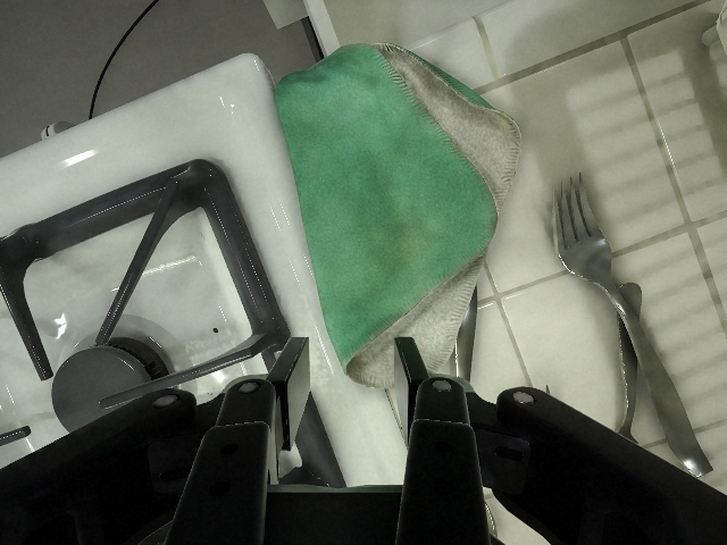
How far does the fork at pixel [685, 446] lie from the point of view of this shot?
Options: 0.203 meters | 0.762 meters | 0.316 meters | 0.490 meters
0.203 meters
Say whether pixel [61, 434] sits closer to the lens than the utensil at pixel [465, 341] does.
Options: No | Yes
No
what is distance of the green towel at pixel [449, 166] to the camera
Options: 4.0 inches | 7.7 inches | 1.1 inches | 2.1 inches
7.7 inches
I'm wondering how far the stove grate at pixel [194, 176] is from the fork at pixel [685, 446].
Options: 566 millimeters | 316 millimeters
316 millimeters
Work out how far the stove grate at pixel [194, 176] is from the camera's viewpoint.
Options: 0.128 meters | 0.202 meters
0.202 meters
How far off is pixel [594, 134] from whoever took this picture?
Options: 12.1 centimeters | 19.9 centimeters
19.9 centimeters
